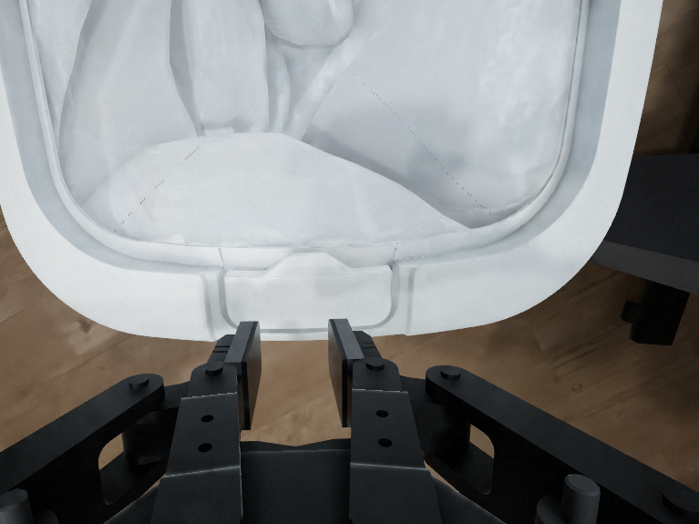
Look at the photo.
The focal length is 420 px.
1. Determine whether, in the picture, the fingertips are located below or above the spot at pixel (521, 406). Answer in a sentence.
In the picture, the fingertips are above the spot at pixel (521, 406).
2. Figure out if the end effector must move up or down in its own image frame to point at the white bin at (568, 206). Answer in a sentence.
From the wrist cam's viewpoint, getting the tool on the white bin at (568, 206) means going up.
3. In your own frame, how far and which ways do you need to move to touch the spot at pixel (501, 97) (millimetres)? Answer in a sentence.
From the current fingertip position, the spot at pixel (501, 97) is reached by moving 106 mm to the right, 100 mm up and 83 mm forward.
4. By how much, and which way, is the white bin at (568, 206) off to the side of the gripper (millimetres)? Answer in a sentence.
In the left-right direction, the white bin at (568, 206) is displaced from the claw by 127 mm to the right.
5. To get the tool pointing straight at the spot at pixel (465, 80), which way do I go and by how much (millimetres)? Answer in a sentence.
Centering the claw on the spot at pixel (465, 80) means moving it 91 mm to the right and 111 mm up.
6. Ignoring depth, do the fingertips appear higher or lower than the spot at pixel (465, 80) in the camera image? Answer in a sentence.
The fingertips are lower in the camera image.
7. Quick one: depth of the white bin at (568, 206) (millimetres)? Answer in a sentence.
The white bin at (568, 206) is at a depth of 194 mm.
